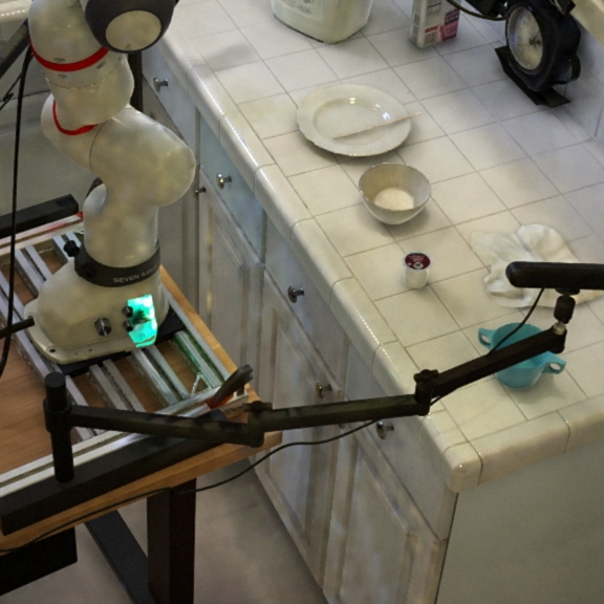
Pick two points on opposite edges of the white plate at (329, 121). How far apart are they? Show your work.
True span ≈ 21.3 cm
Opposite edges: (295, 120), (411, 120)
Span in the image = 411 - 295 = 116 px
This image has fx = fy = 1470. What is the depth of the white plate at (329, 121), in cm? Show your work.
Depth = focal length * true span / span in the image = 1470 * 21.3 / 116 = 269.9 cm
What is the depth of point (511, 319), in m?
2.390
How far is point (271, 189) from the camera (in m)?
2.577
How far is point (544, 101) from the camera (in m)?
2.776
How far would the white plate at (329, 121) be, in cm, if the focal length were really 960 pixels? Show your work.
Depth = focal length * true span / span in the image = 960 * 21.3 / 116 = 176.3 cm
